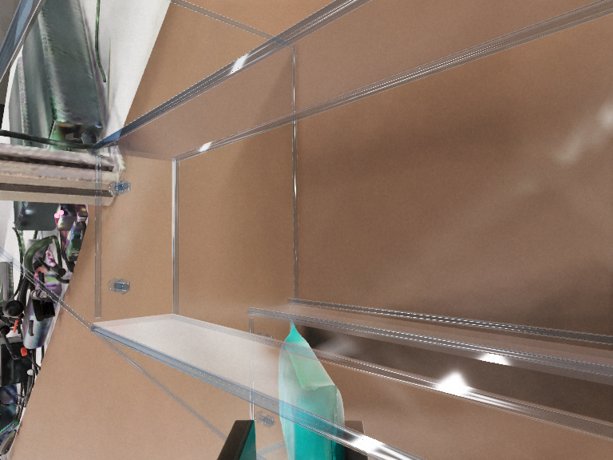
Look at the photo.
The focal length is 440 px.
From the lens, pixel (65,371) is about 614mm away.
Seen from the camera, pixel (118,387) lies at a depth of 455mm.
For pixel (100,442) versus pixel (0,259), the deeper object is pixel (0,259).
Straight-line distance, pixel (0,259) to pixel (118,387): 918mm.
